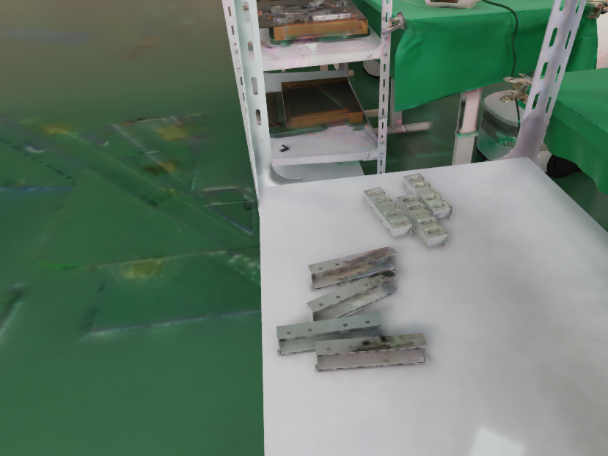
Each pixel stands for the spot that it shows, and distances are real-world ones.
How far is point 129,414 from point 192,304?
447 mm

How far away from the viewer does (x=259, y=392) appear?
124.9cm

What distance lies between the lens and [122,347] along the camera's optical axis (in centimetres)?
145.1

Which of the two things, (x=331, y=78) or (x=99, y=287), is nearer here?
(x=99, y=287)

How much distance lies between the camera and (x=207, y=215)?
208.7 cm

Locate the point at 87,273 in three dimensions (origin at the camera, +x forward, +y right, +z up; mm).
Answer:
(1802, -871, -189)

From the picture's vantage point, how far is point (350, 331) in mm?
484

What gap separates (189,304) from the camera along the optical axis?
5.218 feet

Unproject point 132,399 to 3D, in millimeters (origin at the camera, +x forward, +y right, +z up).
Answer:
(1274, -504, -510)

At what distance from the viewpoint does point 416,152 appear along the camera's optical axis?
243.5 cm

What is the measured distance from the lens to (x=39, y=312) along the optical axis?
1631 millimetres

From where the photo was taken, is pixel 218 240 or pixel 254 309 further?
pixel 218 240

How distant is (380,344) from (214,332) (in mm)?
1122

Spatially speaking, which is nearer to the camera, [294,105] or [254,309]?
[254,309]

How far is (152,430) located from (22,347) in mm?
634

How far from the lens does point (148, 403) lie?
125.8cm

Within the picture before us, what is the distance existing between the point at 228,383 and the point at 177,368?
18.5cm
